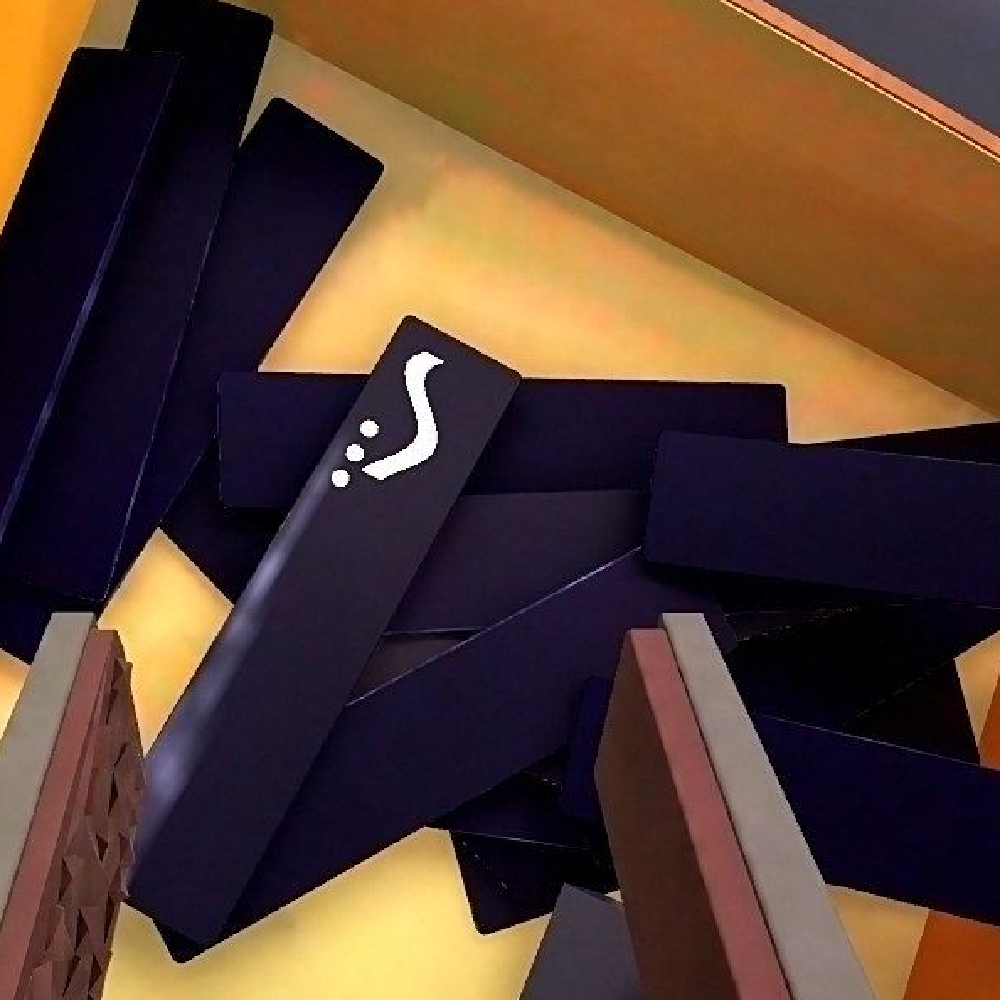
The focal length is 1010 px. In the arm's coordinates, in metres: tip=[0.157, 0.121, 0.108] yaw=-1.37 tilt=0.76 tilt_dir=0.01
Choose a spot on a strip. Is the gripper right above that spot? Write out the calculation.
Strip: pixel (24, 293)
Spot straight below the gripper: (292, 677)
Offset right in the image ≈ -0.042 m
Offset up in the image ≈ 0.062 m
Image right, in the arm's axes = (cos(yaw), sin(yaw)) = (cos(-1.37), sin(-1.37)) = (0.199, -0.980)
Image up, in the arm's axes = (-sin(yaw), cos(yaw)) = (0.980, 0.199)
Move = offset right × image right + offset up × image up = -0.042 × (0.199, -0.980) + 0.062 × (0.980, 0.199) = (0.052, 0.053) m
Goal = tip + move = (0.157, 0.121) + (0.052, 0.053) = (0.209, 0.174) m
Length of the move = √(0.052² + 0.053²) = 0.074 m
Lined up (within 0.02 m)? 0.074 ≥ 0.02, so no
